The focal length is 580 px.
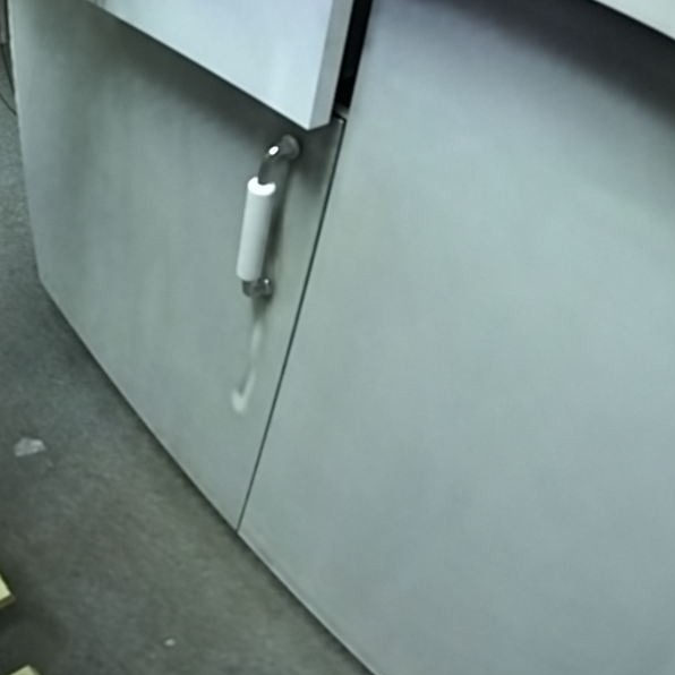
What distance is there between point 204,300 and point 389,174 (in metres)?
0.280

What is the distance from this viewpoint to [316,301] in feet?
1.402

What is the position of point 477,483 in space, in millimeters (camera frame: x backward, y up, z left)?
(-396, -104, -99)

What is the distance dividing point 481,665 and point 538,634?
11.2 cm

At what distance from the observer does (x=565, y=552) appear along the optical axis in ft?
1.197

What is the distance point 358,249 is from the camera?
0.372 metres

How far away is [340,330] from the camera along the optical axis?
0.423 meters

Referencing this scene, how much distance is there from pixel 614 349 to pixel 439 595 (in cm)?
31.7

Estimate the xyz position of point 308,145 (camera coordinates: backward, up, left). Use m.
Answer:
(-0.357, 0.123, 0.017)

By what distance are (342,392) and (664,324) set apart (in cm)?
26.0

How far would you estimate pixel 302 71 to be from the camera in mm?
289

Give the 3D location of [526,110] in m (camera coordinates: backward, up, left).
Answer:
(-0.249, 0.102, -0.092)

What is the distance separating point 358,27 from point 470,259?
160 millimetres

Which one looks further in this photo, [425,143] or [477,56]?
[425,143]

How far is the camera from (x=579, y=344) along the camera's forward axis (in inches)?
11.48

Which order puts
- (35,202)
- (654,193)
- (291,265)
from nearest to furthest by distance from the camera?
(654,193) → (291,265) → (35,202)

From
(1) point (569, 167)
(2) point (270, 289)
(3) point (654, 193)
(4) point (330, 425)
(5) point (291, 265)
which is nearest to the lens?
(3) point (654, 193)

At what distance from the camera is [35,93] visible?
64.0 centimetres

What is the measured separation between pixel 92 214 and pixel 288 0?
0.484 metres

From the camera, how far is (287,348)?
484 millimetres

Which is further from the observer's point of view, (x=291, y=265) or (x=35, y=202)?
(x=35, y=202)

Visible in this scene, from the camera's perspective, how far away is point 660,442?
0.281m

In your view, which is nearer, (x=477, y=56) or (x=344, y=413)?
(x=477, y=56)
